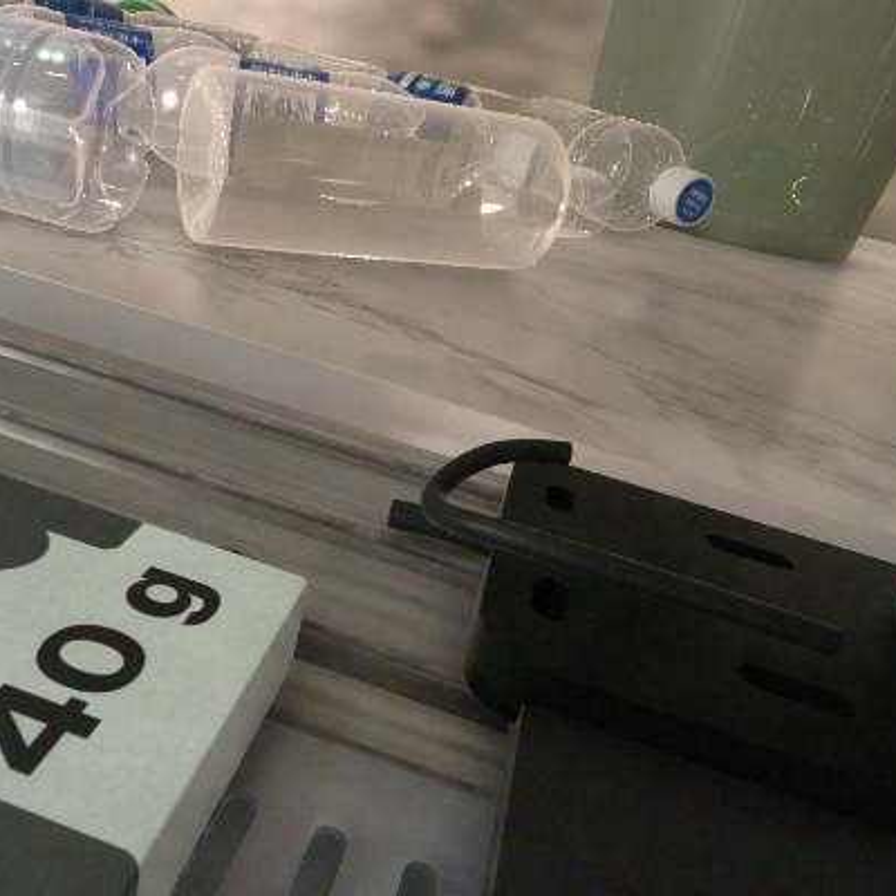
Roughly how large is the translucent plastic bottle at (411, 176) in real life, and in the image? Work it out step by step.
True size ~ 18.0 cm
Endpoints: (177, 150), (613, 199)
Size in the image = sqrt((613 - 177)**2 + (199 - 150)**2) = 439 px
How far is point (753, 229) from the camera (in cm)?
53.7
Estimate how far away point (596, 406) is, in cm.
22.7
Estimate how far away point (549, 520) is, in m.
0.143
